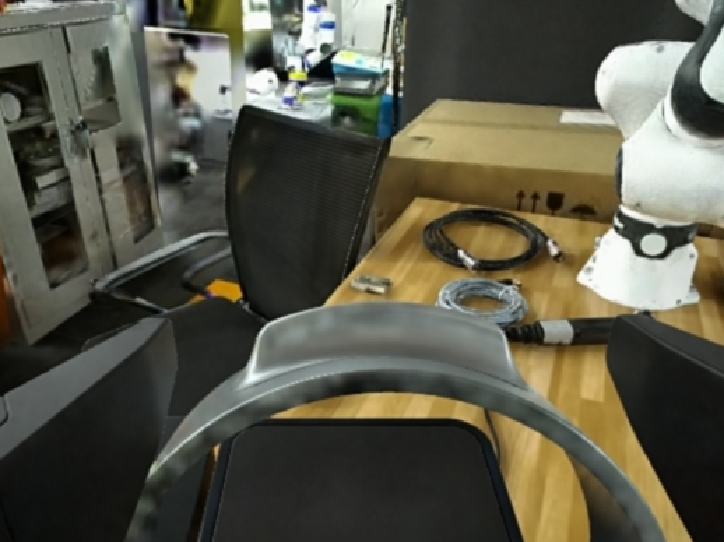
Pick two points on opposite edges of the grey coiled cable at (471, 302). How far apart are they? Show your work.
Real size ≈ 13.9 cm
Edges: (438, 301), (526, 304)
Apparent size = √((526 − 438)² + (304 − 301)²) = 88 px
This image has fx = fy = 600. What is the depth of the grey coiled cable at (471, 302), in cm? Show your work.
Depth = focal length × real size / apparent size = 600 × 13.9 / 88 = 94.8 cm
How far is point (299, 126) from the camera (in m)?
1.225
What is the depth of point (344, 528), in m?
0.223
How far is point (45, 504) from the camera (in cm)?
6.9
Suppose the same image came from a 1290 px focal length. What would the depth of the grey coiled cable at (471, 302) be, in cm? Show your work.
Depth = focal length × real size / apparent size = 1290 × 13.9 / 88 = 203.8 cm
